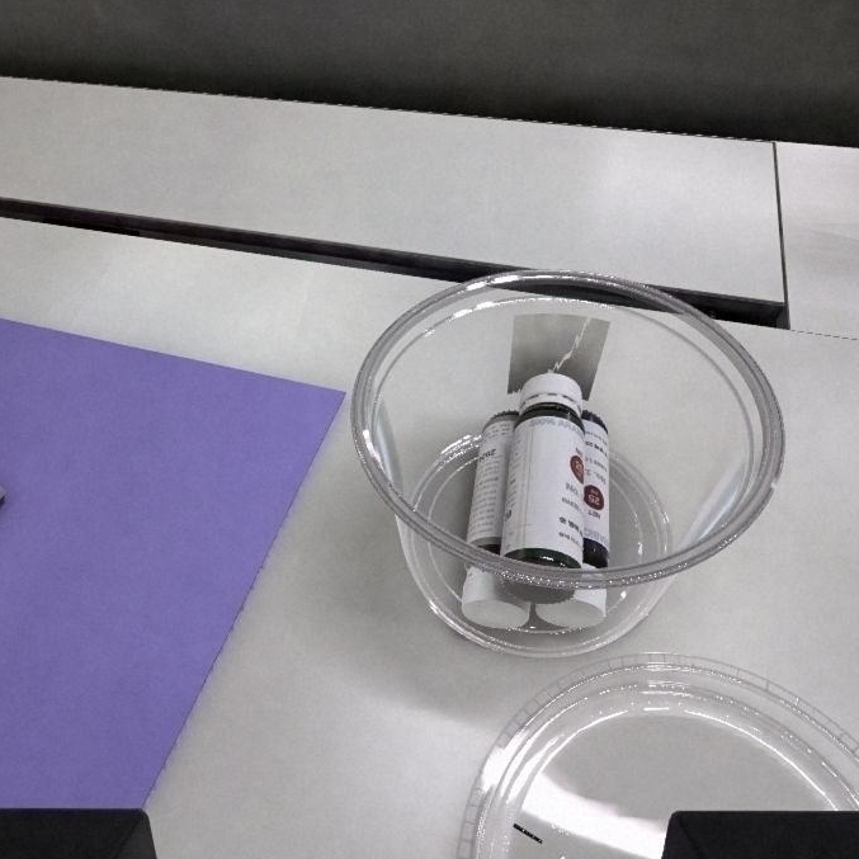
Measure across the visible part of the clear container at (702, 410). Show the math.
Physical span ≈ 12.1 cm
Edge pixels: (407, 570), (699, 310)
Span in pixels = √((699 - 407)² + (570 - 310)²) = 391 px
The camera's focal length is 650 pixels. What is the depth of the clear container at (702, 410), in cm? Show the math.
Distance = focal length × physical span / span in pixels = 650 × 12.1 / 391 = 20.1 cm
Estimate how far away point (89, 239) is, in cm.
37.1
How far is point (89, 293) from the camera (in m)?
0.340
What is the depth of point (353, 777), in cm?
19.2
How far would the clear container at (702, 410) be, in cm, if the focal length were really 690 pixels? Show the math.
Distance = focal length × physical span / span in pixels = 690 × 12.1 / 391 = 21.4 cm
